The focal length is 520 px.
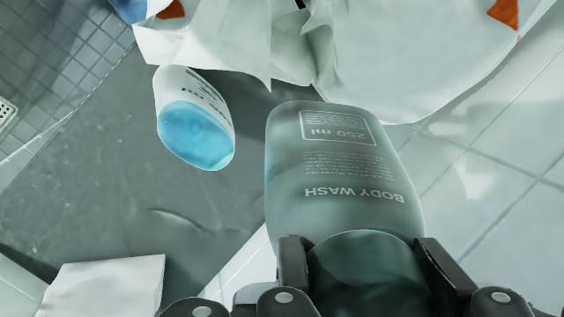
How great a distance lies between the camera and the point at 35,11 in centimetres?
127.6

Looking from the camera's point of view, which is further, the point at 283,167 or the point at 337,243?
the point at 283,167

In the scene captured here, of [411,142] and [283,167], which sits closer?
[283,167]

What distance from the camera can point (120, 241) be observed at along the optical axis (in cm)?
50.7

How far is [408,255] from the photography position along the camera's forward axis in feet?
0.489

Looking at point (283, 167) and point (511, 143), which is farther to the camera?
point (511, 143)

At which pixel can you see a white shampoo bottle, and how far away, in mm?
(181, 92), 315 mm

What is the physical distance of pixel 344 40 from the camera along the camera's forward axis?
0.302 meters

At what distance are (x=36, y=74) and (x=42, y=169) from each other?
95.1 centimetres

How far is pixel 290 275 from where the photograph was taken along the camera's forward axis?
13.4 centimetres

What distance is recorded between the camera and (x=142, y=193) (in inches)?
19.64

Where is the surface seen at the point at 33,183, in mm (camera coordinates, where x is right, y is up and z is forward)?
(-229, -23, 479)

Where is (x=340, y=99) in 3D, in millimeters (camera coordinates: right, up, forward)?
(36, 36, 321)

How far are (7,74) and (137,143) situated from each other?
3.288ft

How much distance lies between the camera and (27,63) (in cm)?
130.2

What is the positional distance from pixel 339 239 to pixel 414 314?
2.9 cm

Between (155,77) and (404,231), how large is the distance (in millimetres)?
284

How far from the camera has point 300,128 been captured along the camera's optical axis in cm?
22.2
